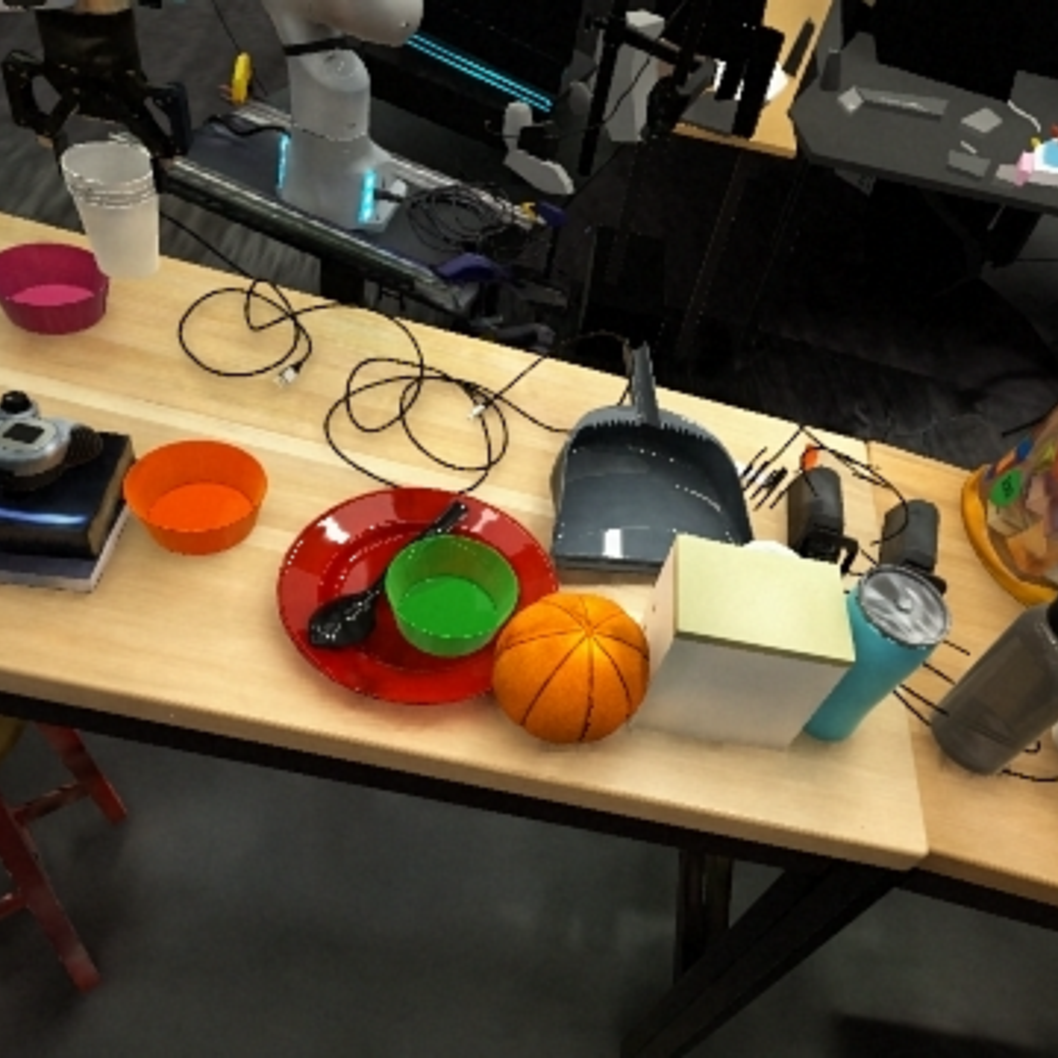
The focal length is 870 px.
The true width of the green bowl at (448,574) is 0.123m.
